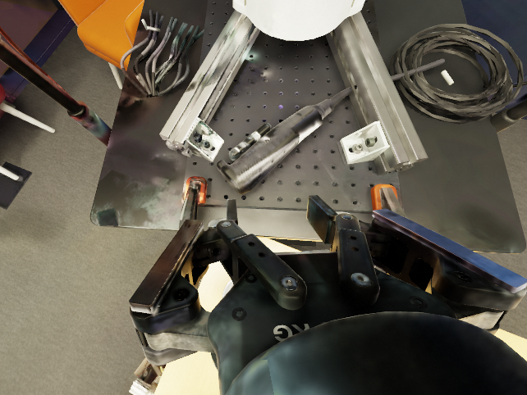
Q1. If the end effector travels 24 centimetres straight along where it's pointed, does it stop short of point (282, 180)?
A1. no

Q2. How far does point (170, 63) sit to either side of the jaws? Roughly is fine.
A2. left 13 centimetres

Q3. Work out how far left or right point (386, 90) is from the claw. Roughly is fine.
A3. right 18 centimetres

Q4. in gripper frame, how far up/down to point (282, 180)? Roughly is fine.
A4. down 2 centimetres

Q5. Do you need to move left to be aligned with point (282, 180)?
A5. no

